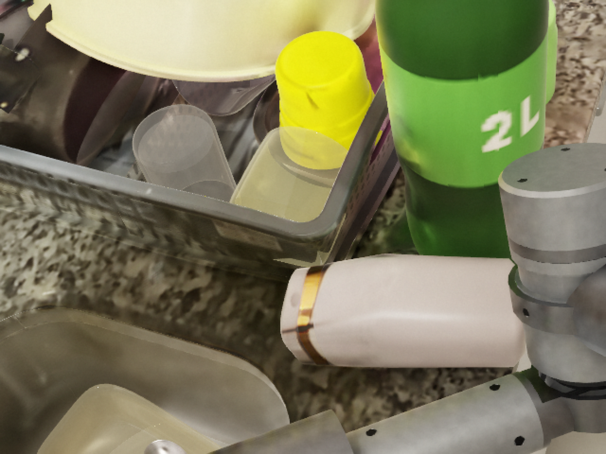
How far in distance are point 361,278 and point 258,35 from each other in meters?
0.196

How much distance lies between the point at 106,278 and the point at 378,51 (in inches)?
11.42

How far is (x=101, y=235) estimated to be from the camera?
0.759 m

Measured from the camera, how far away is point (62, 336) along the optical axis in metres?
0.764

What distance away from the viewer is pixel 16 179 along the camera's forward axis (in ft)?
2.487

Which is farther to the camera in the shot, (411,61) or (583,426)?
(411,61)

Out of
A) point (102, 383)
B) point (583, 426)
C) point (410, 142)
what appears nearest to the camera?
point (583, 426)

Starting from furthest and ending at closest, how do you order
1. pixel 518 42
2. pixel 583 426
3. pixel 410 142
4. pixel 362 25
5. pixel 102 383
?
pixel 102 383
pixel 362 25
pixel 410 142
pixel 518 42
pixel 583 426

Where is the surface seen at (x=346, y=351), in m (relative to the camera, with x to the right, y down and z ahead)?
(0.028, 0.082, 0.609)

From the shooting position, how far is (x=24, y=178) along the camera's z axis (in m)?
0.750

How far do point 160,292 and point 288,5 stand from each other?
0.239 m

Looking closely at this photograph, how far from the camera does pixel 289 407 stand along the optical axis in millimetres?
638

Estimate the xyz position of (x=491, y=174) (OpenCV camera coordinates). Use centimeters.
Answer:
(11.6, -3.2, 56.5)

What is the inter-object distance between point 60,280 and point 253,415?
0.624 feet

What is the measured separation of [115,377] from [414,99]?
1.338 ft

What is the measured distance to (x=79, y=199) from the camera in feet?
2.431

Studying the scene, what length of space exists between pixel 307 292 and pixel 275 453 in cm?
21.6

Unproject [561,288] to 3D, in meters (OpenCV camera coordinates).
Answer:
(0.113, 0.027, 0.404)

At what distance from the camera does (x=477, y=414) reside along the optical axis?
42.5cm

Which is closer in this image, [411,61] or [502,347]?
[411,61]

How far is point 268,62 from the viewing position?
2.242 feet

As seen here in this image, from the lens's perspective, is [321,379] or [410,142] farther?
[321,379]

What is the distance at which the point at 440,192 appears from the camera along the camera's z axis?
58.6 cm
